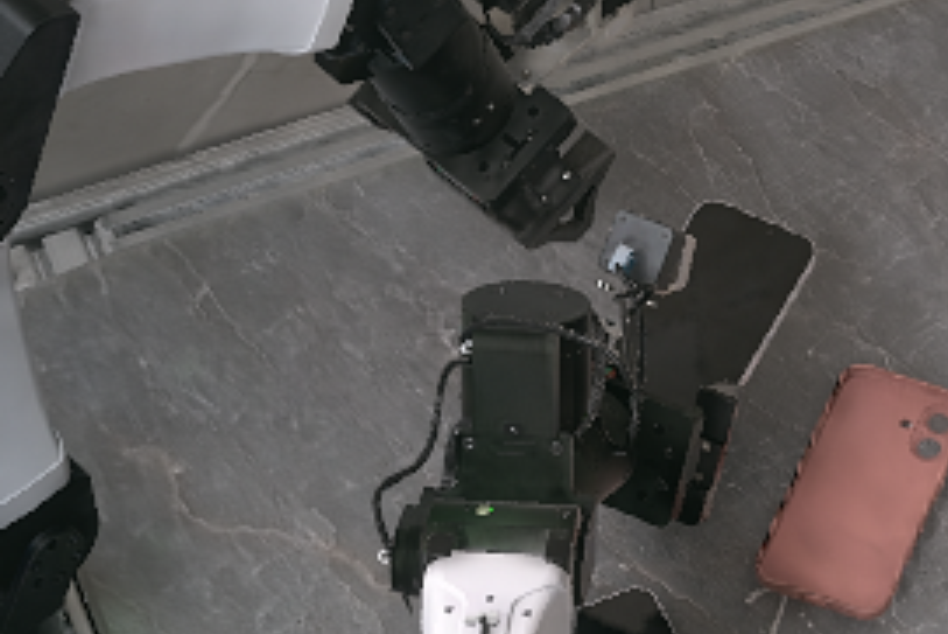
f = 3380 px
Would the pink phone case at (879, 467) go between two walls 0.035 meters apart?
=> no
